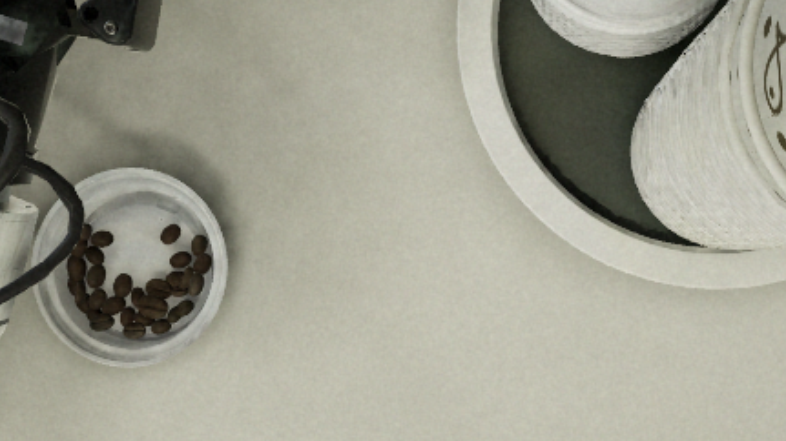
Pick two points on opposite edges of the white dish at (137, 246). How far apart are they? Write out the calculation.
True size: about 9.4 cm
Edges: (99, 362), (175, 178)
Apparent size = sqrt((175 - 99)^2 + (362 - 178)^2) = 199 px
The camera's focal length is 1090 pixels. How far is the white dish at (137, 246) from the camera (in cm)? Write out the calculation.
Distance from the camera = focal length * true size / apparent size = 1090 * 9.4 / 199 = 51.5 cm
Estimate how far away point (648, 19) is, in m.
0.442
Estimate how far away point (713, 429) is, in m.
0.513
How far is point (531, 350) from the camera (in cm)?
51.9
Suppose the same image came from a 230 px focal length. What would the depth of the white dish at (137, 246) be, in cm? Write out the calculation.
Distance from the camera = focal length * true size / apparent size = 230 * 9.4 / 199 = 10.9 cm
